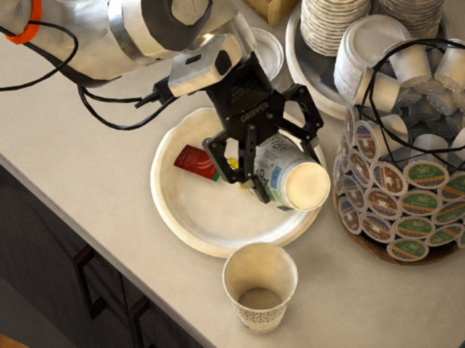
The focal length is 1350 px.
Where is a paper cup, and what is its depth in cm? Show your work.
Pixel: (264, 280)
Edges: (231, 299), (298, 270)
Size in pixels = √((298 − 231)² + (299 − 270)²) = 73 px
True size ≈ 8.6 cm
Depth = focal length × true size / size in pixels = 1350 × 8.6 / 73 = 159.0 cm
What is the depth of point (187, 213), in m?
1.720
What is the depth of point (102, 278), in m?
1.887
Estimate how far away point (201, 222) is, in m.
1.715
